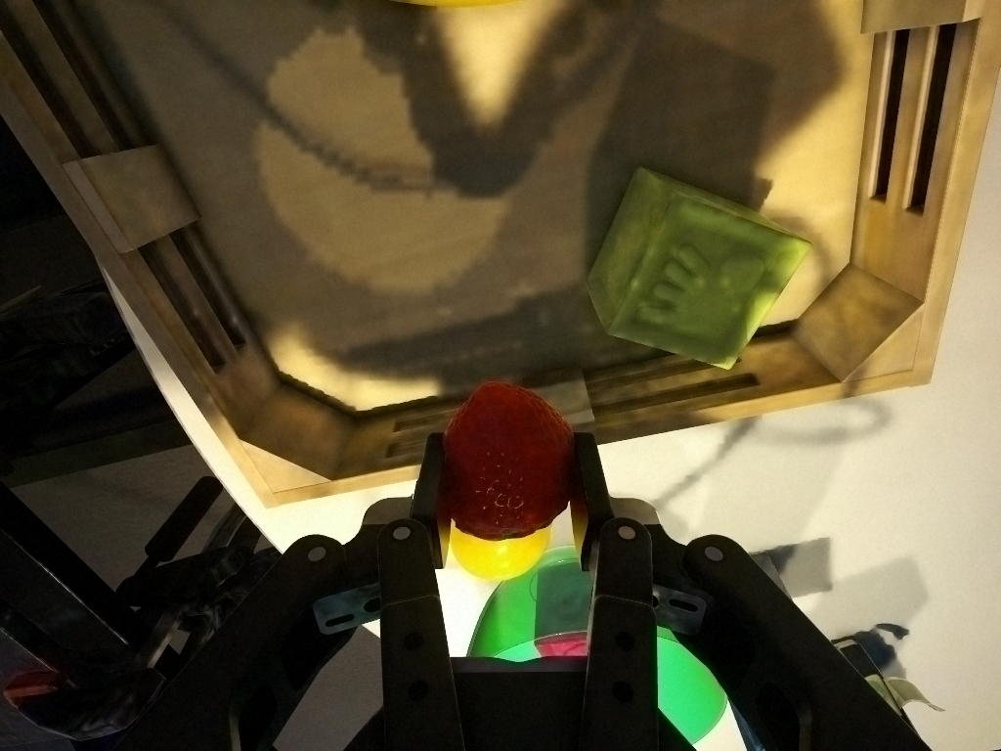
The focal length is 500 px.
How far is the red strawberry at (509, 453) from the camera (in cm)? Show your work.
Physical span ≈ 4.7 cm
Edge pixels: (503, 382), (517, 538)
Span in the image = sqrt((517 - 503)^2 + (538 - 382)^2) = 157 px
Distance from the camera = focal length * physical span / span in the image = 500 * 4.7 / 157 = 15.0 cm
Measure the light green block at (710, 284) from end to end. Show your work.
Physical span ≈ 7.3 cm
Edge pixels: (605, 238), (769, 311)
Span in the image = sqrt((769 - 605)^2 + (311 - 238)^2) = 180 px
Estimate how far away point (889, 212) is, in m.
0.196
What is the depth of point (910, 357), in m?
0.199
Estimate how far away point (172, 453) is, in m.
1.242
